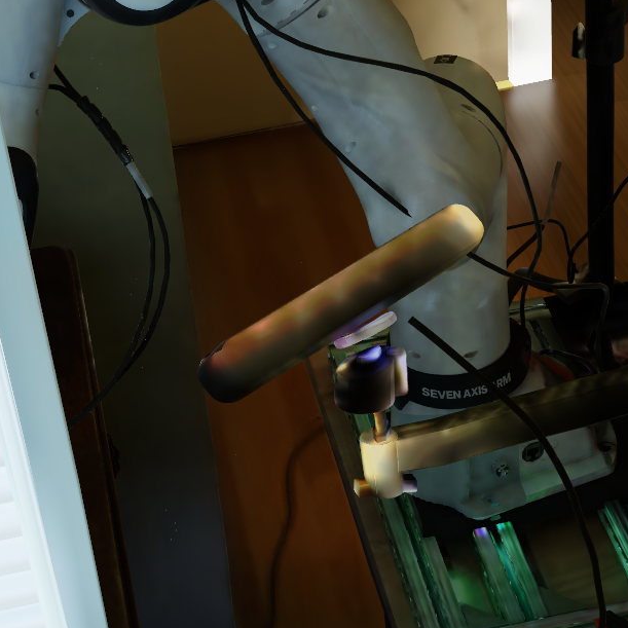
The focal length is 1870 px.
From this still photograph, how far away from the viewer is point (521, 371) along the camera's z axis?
1716 mm

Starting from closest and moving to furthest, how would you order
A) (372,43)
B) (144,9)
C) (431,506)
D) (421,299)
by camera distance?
(144,9), (372,43), (421,299), (431,506)

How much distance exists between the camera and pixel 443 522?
1.736 meters

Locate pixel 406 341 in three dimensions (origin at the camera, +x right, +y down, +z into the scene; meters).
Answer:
(0.083, 0.025, 1.677)

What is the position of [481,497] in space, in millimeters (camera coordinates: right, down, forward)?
(156, 171, 1739)

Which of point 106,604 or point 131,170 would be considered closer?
point 131,170

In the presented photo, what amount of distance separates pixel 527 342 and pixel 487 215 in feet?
0.796

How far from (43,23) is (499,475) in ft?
1.969

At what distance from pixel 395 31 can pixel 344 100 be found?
0.070 m

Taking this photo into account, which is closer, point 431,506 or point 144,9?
point 144,9

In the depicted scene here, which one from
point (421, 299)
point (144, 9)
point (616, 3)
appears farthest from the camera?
point (616, 3)

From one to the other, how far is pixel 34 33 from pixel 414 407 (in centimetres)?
50.7

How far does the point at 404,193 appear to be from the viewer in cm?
150.2

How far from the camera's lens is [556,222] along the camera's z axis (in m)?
2.107

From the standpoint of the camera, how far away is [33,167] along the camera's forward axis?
1.465 m

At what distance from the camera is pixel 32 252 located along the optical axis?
2219 mm

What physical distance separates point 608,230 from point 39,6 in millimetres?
799

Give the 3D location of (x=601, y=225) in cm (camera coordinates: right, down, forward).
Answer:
(31.2, -9.6, 201.6)

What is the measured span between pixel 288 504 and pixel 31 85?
1.714 m

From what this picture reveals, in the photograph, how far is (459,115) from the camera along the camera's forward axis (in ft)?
5.145

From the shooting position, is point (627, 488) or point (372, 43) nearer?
point (372, 43)

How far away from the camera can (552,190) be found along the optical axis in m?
1.901

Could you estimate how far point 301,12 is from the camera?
1.493 m
